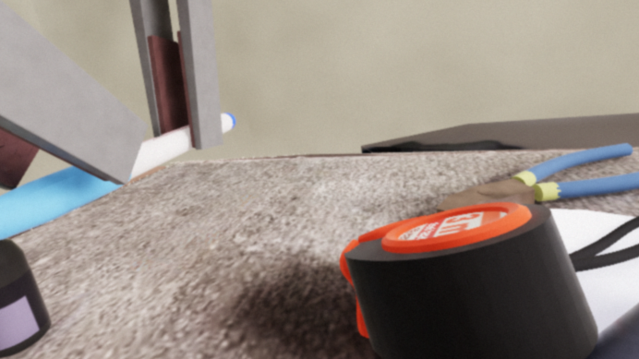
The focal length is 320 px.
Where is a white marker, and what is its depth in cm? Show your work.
Position in the image: (9, 207)
Edges: (26, 183), (42, 224)
Size in pixels = sqrt((42 - 26)^2 + (224 - 183)^2) = 44 px
Physical size: about 1.2 cm
Depth = focal length * physical size / size in pixels = 320 * 1.2 / 44 = 8.7 cm
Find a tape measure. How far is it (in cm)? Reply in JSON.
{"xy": [475, 303], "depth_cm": 8.6}
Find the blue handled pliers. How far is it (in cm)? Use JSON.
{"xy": [478, 195], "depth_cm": 22.5}
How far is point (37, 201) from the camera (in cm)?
8.6
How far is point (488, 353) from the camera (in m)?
0.09
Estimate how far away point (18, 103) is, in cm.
6.5
